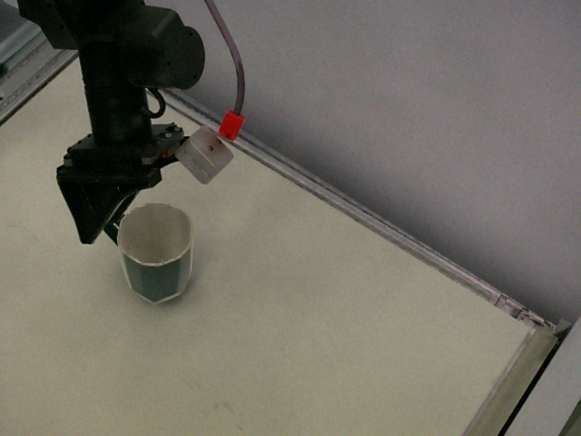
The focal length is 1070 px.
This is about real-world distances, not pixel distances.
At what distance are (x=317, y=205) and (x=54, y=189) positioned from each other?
33.1 centimetres

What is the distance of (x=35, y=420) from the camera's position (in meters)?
1.184

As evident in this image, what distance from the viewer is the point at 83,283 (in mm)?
1280

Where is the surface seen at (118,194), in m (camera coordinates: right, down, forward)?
(-0.163, -0.022, 1.019)

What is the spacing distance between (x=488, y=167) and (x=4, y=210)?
1.938 feet

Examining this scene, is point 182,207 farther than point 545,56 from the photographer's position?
Yes

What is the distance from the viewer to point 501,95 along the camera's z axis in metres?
1.116

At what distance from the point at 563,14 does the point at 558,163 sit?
196mm

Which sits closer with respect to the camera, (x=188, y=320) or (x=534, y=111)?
(x=534, y=111)

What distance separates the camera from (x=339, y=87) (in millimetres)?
1276

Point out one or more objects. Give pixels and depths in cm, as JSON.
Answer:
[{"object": "dark green cup", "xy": [162, 251], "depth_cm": 128.9}]

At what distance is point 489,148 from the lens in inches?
46.68

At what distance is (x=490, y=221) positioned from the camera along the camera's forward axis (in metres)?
1.276

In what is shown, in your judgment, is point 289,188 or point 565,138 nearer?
point 565,138

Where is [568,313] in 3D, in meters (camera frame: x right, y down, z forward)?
(0.340, 0.117, 1.310)

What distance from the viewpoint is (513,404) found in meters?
1.248

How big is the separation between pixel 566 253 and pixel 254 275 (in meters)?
0.369

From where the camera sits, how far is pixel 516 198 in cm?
121.8
